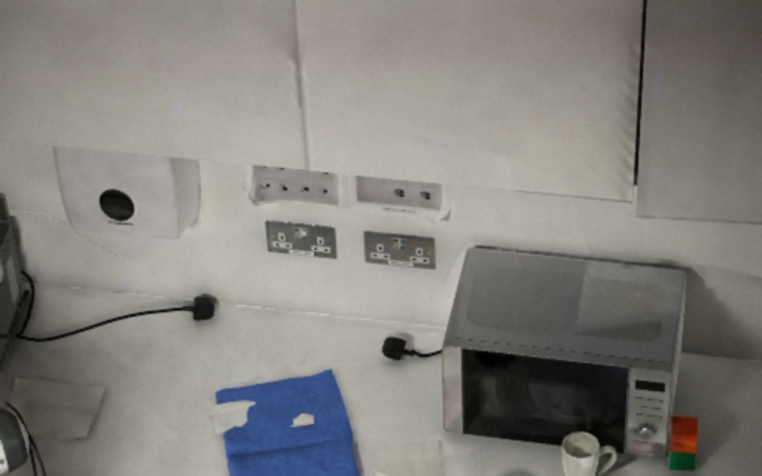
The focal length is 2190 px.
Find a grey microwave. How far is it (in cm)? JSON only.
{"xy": [527, 381], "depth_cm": 417.4}
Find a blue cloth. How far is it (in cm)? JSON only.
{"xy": [307, 457], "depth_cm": 428.8}
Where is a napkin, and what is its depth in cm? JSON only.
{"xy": [48, 402], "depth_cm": 443.2}
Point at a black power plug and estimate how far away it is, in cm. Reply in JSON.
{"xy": [396, 348], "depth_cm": 447.1}
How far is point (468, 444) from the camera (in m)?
4.311
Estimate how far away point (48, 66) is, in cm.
391.4
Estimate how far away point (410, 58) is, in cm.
374.3
